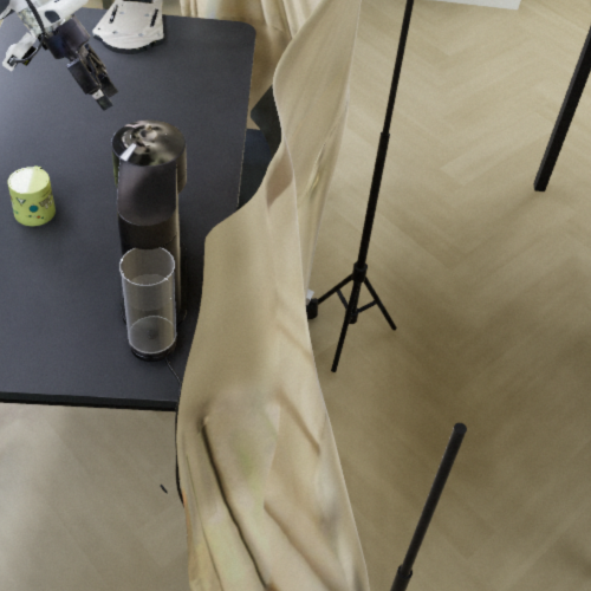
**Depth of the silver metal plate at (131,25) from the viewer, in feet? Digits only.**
7.8

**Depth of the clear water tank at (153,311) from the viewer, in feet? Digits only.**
5.1

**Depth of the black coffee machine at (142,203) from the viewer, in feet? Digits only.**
5.0

